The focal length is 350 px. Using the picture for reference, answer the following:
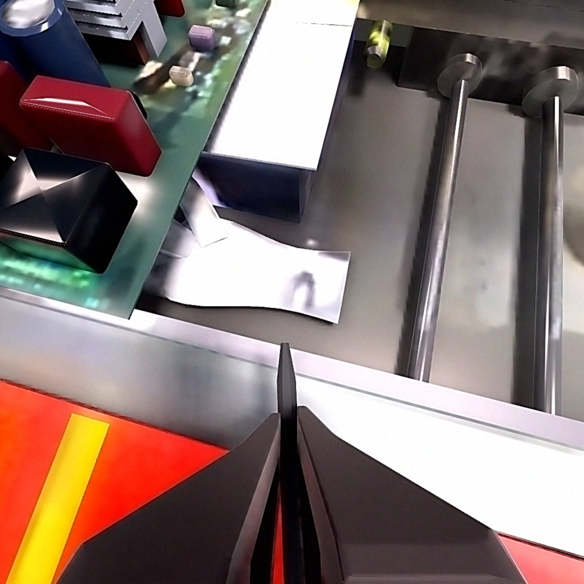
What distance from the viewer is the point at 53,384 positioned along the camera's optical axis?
0.549 feet

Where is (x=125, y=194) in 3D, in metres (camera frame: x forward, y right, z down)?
(0.189, -0.091, -0.053)

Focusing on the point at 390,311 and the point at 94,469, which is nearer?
the point at 94,469

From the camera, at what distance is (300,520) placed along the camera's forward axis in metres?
0.09

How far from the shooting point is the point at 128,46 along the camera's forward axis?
23.0cm

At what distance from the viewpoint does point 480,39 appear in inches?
12.10

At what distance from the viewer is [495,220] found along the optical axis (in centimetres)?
31.1

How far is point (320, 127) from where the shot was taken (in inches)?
9.83

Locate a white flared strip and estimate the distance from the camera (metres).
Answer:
(255, 269), 0.282 metres

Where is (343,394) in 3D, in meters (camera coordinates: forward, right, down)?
(0.161, 0.024, 0.048)

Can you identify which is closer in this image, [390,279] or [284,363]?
[284,363]

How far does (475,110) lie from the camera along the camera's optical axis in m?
0.35

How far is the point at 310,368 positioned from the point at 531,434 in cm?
10.3

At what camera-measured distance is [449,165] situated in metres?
0.30

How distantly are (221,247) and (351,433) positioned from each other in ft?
0.62

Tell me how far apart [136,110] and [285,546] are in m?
0.20

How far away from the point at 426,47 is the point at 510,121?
11.2 cm

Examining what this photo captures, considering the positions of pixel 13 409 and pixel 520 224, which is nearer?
pixel 13 409
